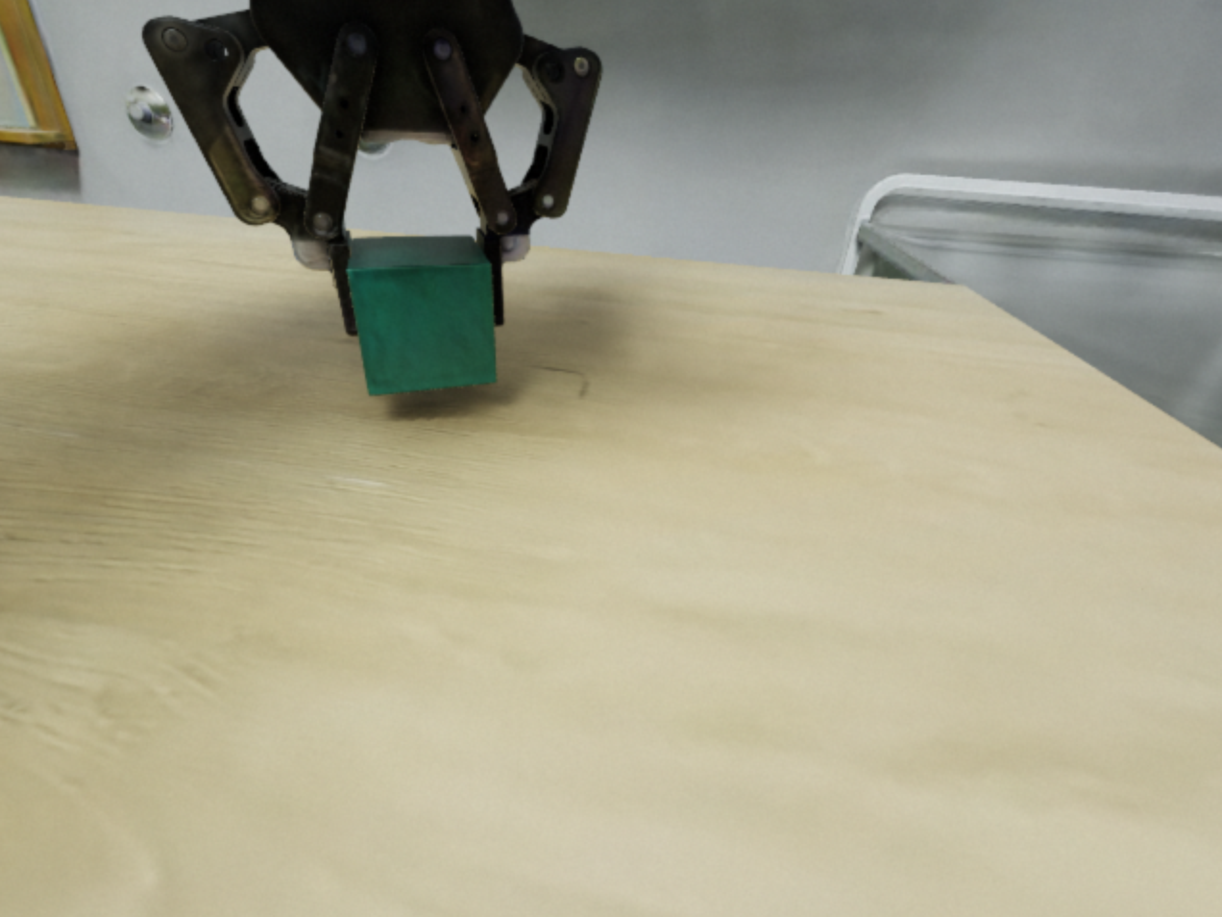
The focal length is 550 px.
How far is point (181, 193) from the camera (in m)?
0.923
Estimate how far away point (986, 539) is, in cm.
18.0
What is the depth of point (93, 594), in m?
0.142
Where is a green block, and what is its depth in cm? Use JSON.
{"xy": [394, 297], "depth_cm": 19.7}
